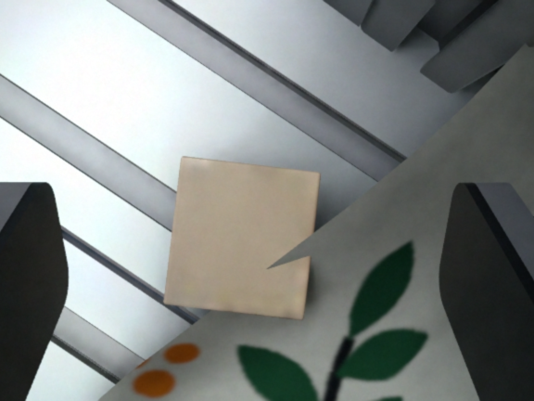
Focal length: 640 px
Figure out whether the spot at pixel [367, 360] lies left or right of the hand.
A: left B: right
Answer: B
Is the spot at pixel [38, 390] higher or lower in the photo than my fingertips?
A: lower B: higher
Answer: A
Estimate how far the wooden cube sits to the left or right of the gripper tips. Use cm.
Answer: Left by 0.5 centimetres.
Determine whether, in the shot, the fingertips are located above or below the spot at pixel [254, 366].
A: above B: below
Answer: A
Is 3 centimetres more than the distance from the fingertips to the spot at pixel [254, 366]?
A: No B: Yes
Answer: A
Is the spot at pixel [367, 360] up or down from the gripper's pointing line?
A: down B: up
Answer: A
